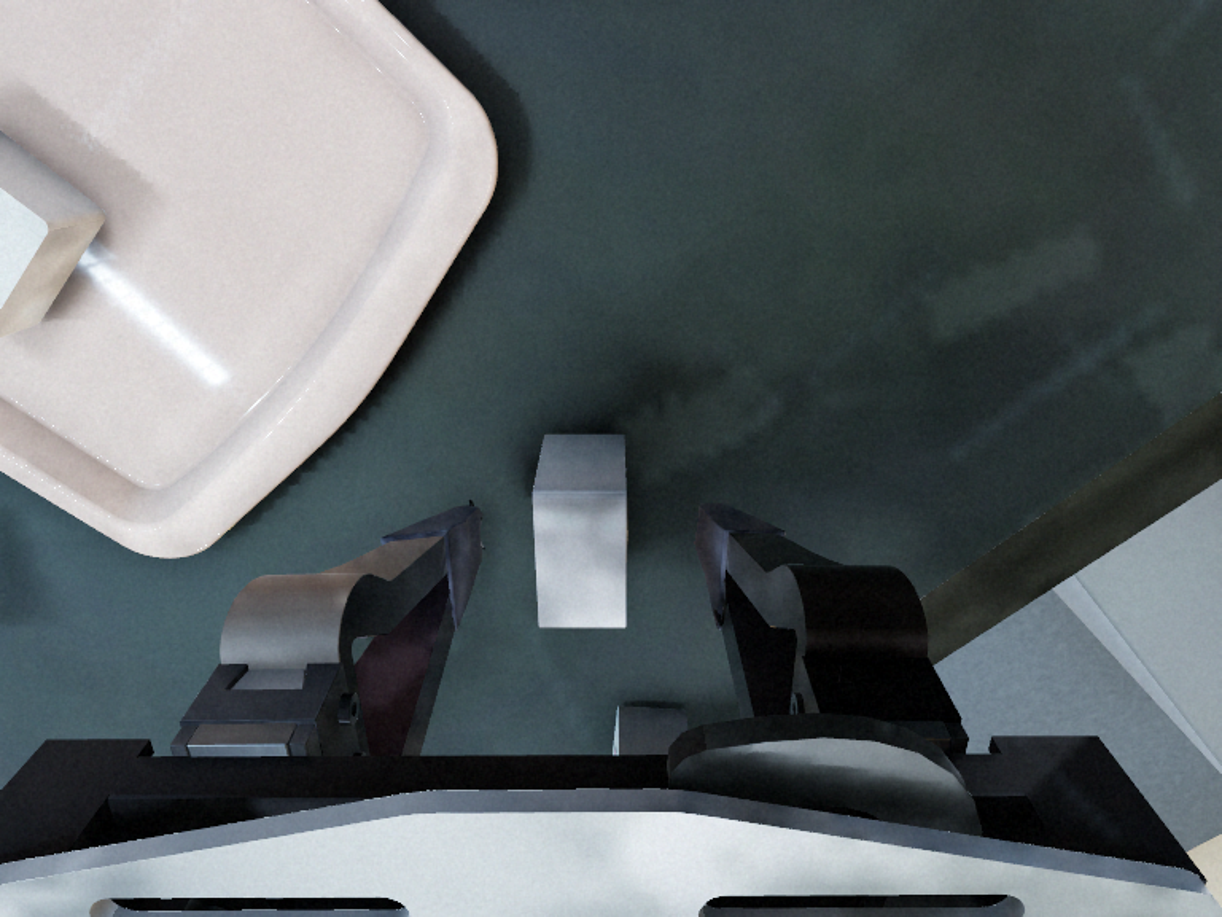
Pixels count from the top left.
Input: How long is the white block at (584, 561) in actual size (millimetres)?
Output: approximately 49mm
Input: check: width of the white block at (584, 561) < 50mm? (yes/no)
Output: yes
